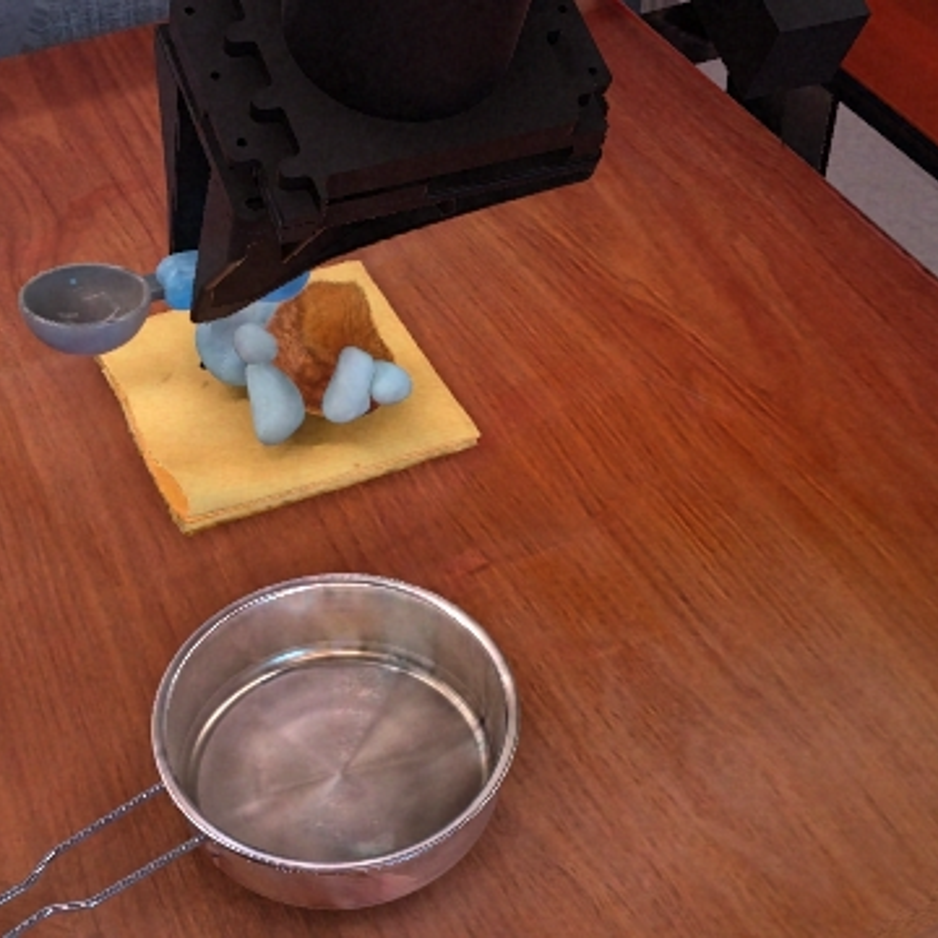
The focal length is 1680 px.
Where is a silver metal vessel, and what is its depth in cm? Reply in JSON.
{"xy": [371, 725], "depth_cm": 47.7}
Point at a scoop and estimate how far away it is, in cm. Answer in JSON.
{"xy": [89, 319], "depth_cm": 48.0}
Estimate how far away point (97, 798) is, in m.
0.463
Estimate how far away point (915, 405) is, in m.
0.570
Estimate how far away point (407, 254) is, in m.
0.637
